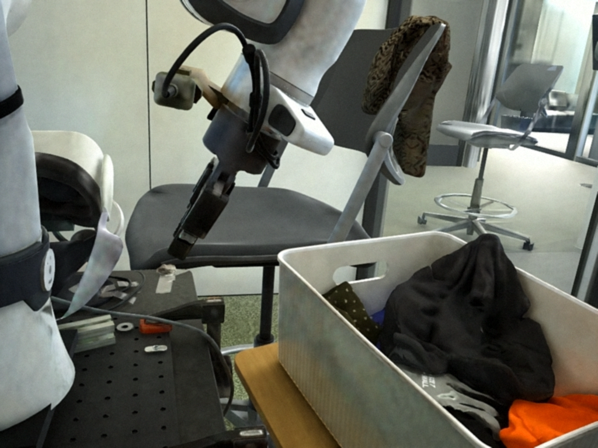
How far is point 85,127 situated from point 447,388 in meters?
1.835

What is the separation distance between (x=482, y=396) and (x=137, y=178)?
1803mm

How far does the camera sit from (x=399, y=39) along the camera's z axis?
3.145 ft

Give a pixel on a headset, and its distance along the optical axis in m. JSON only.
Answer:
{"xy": [62, 166], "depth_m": 0.574}

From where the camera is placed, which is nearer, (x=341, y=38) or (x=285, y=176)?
(x=341, y=38)

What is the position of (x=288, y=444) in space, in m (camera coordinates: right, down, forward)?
(-0.012, 0.246, 0.562)

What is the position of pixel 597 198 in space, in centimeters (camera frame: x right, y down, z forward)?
(61.6, -5.2, 103.8)

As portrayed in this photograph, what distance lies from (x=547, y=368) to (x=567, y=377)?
33mm

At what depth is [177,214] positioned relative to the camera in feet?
3.614

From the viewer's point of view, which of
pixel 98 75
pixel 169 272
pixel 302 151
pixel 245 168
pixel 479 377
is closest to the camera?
pixel 245 168

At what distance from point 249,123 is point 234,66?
0.235 ft

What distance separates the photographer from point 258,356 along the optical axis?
0.710 m

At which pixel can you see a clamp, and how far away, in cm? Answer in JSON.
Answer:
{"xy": [215, 307], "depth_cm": 60.9}

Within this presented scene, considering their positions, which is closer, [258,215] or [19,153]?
[19,153]

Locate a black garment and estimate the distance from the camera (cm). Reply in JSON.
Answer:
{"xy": [474, 342], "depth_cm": 62.6}

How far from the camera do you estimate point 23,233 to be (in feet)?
1.257

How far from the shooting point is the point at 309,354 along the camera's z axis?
0.596 metres

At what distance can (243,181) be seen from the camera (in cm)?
220.9

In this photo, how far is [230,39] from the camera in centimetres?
201.3

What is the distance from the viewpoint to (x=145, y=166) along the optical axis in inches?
82.54
